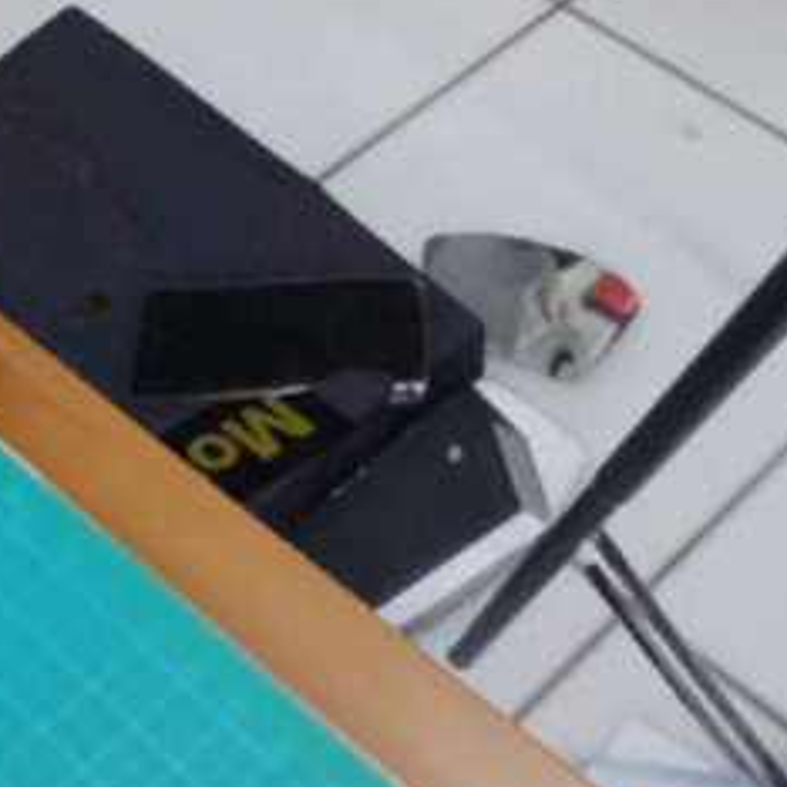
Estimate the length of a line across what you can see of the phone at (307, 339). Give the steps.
Real span ≈ 13.6 cm
Edge pixels: (137, 339), (426, 339)
Span in pixels = 426 - 137 = 289 px
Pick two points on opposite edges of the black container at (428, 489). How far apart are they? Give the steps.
Real span ≈ 8.0 cm
Edge pixels: (390, 444), (496, 571)
Span in pixels = √((496 - 390)² + (571 - 444)²) = 165 px
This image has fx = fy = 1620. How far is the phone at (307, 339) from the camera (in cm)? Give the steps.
Depth = focal length · real span / span in pixels = 1620 · 13.6 / 289 = 76.2 cm
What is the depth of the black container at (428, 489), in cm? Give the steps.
Depth = focal length · real span / span in pixels = 1620 · 8.0 / 165 = 78.5 cm
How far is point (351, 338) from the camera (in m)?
0.77
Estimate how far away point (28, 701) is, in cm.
25.8
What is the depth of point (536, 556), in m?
0.60
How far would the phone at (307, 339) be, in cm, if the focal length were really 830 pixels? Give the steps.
Depth = focal length · real span / span in pixels = 830 · 13.6 / 289 = 39.1 cm
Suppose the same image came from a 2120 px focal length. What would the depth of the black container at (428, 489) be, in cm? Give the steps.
Depth = focal length · real span / span in pixels = 2120 · 8.0 / 165 = 102.8 cm
